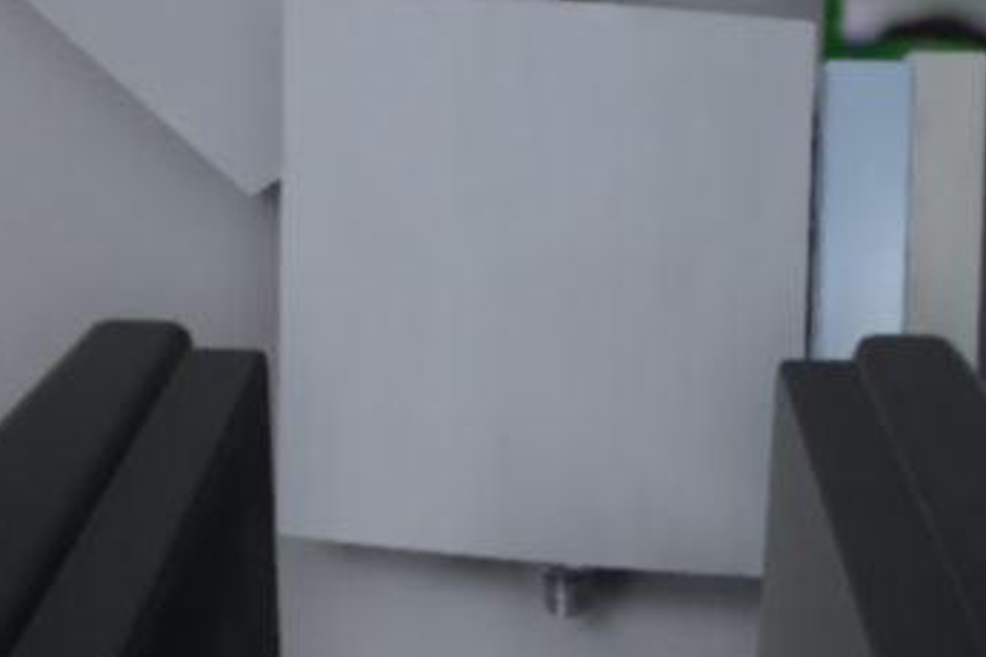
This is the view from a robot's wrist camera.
(1) How distant is the point at <767, 181> from the gripper fingertips?
A: 35 mm
B: 55 mm
C: 85 mm
D: 132 mm
Solution: A
(2) Can you tell me how I should move the hand, sideways, vertically and forward or back, to get to the point at <301, 138>?
Solution: 13 mm left / 11 mm up / 36 mm forward.
(3) Would the point at <627, 655> remain out ahead of the end effector after it moves 70 mm forward?
A: No
B: Yes
Solution: A
(4) wrist cam says up or down from the gripper's centerline for the point at <627, 655>?
A: down
B: up
Solution: A
(5) Exercise: find the lateral displacement from the fingertips to the point at <627, 655>.
Solution: 6 mm right.
